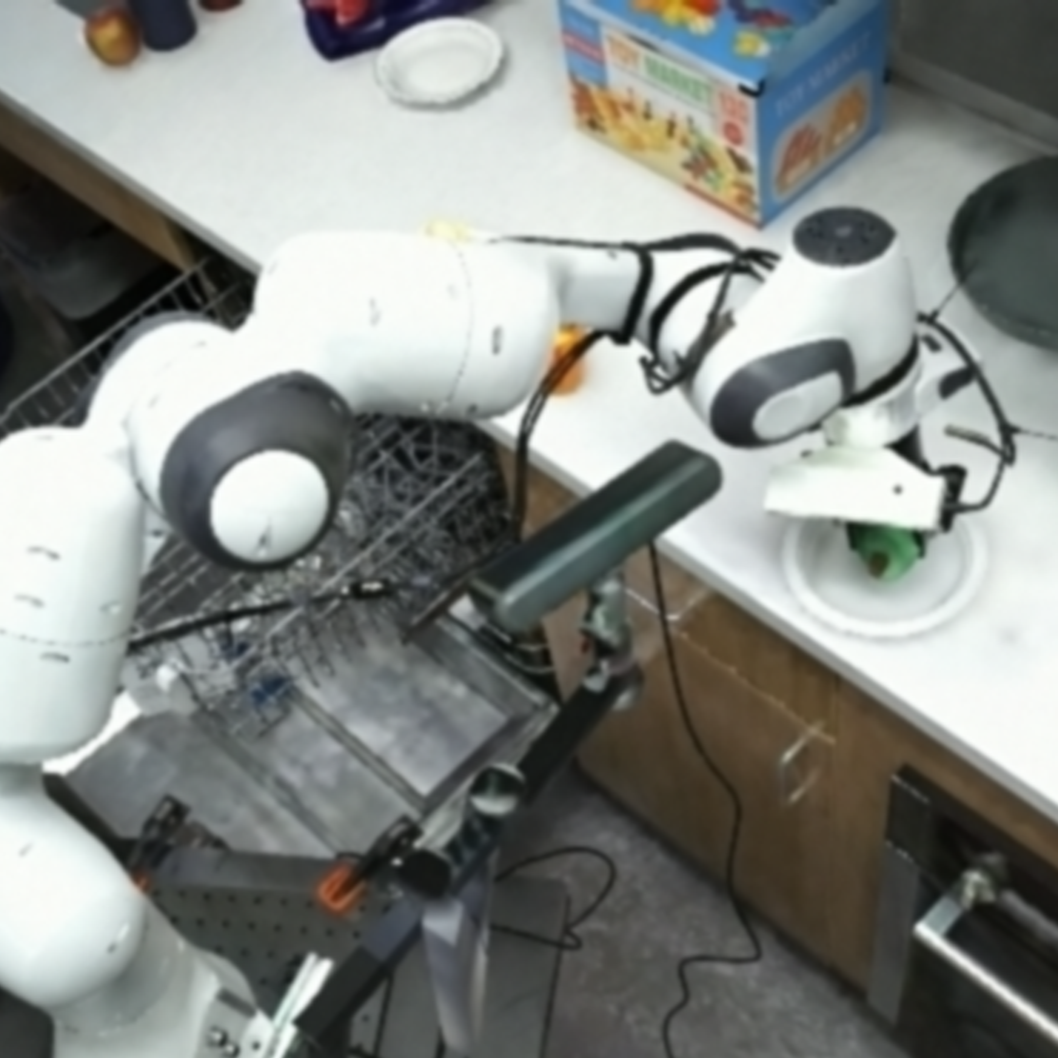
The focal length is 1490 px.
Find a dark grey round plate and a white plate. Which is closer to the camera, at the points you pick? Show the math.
Dark grey round plate: at (1025, 252), depth ≈ 149.4 cm
White plate: at (434, 64), depth ≈ 178.7 cm
Depths: 149.4 < 178.7
Answer: dark grey round plate
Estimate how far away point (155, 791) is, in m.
2.107
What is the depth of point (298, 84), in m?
1.805
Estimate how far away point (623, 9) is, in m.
1.501
